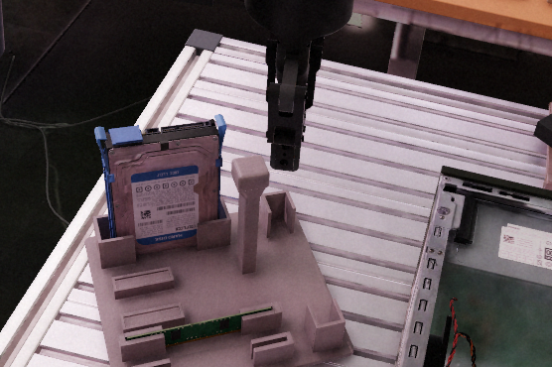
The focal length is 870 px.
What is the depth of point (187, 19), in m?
2.52
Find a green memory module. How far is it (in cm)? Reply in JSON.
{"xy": [195, 331], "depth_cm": 80.9}
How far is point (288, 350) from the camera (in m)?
0.81
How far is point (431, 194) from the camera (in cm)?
102.0
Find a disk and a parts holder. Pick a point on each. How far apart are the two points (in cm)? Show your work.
Disk: at (169, 174), depth ~ 81.9 cm
Parts holder: at (157, 296), depth ~ 85.0 cm
Gap across the image ~ 12.0 cm
Depth gap = 85.0 - 81.9 = 3.1 cm
Distance = sqrt(gap across the image**2 + depth gap**2) = sqrt(12.0**2 + 3.1**2) = 12.4 cm
